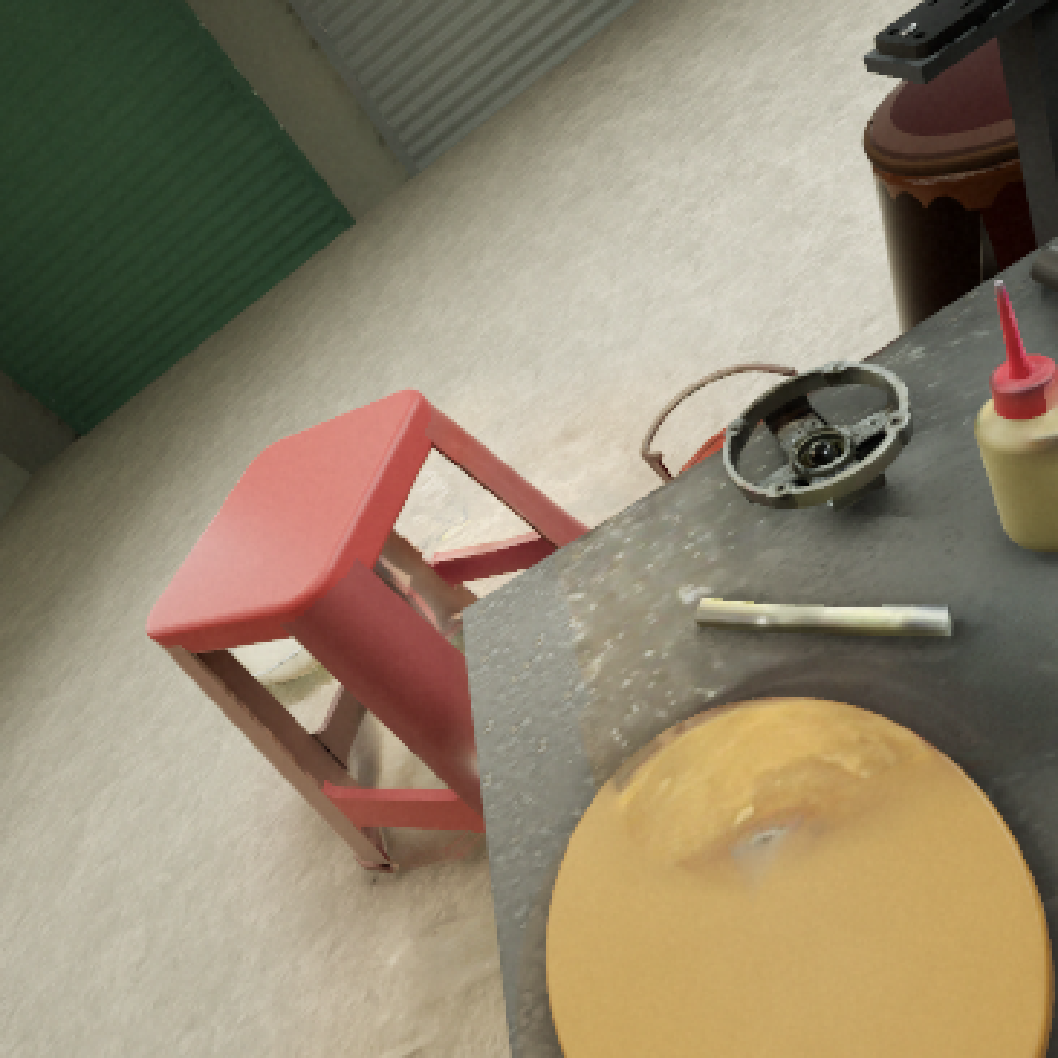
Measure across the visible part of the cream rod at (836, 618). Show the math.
Real size ≈ 13.0 cm
Edges: (694, 615), (953, 621)
Size in the image = sqrt((953 - 694)^2 + (621 - 615)^2) = 259 px
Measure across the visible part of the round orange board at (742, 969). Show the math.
Real size ≈ 19.3 cm
Edges: (547, 969), (1051, 969)
Size in the image = 1051 - 547 = 504 px
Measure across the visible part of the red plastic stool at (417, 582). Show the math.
Real size ≈ 47.1 cm
Edges: (273, 765), (511, 465)
Size in the image = sqrt((511 - 273)^2 + (765 - 465)^2) = 383 px
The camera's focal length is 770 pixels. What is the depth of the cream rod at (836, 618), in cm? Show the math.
Depth = focal length * real size / size in the image = 770 * 13.0 / 259 = 38.6 cm
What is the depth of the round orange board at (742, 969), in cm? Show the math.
Depth = focal length * real size / size in the image = 770 * 19.3 / 504 = 29.5 cm
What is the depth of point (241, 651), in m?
1.55
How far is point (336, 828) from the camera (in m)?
1.05
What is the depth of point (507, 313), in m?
2.18
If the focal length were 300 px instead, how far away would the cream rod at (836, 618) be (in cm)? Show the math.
Depth = focal length * real size / size in the image = 300 * 13.0 / 259 = 15.1 cm
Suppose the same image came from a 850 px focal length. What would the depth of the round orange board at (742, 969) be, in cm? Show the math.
Depth = focal length * real size / size in the image = 850 * 19.3 / 504 = 32.5 cm
